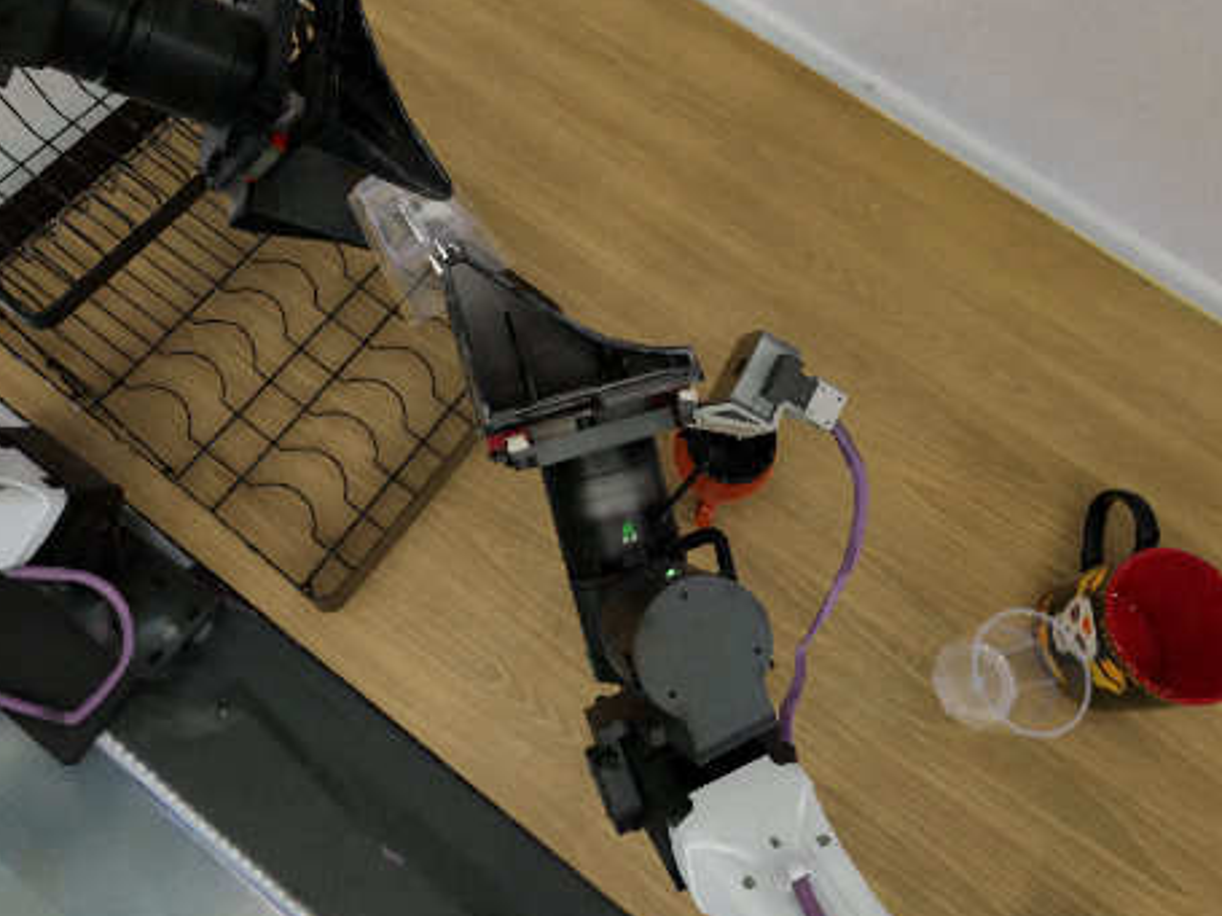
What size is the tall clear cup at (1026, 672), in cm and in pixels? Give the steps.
True span ≈ 10.7 cm
Edge pixels: (934, 664), (1090, 678)
Span in the image = sqrt((1090 - 934)^2 + (678 - 664)^2) = 157 px
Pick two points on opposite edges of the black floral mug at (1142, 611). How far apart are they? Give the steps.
True span ≈ 16.1 cm
Edge pixels: (1088, 507), (1192, 706)
Span in the image = sqrt((1192 - 1088)^2 + (706 - 507)^2) = 225 px
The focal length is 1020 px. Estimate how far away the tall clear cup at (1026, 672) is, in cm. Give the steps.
Distance from the camera = focal length * true span / span in the image = 1020 * 10.7 / 157 = 69.5 cm
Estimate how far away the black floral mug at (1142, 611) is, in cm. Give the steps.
Distance from the camera = focal length * true span / span in the image = 1020 * 16.1 / 225 = 73.0 cm
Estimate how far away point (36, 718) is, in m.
0.691
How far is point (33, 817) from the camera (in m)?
0.689
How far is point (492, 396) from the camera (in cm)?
46.3
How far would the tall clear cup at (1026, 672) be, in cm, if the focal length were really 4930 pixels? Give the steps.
Distance from the camera = focal length * true span / span in the image = 4930 * 10.7 / 157 = 336.0 cm
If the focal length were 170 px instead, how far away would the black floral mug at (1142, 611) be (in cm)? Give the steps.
Distance from the camera = focal length * true span / span in the image = 170 * 16.1 / 225 = 12.2 cm
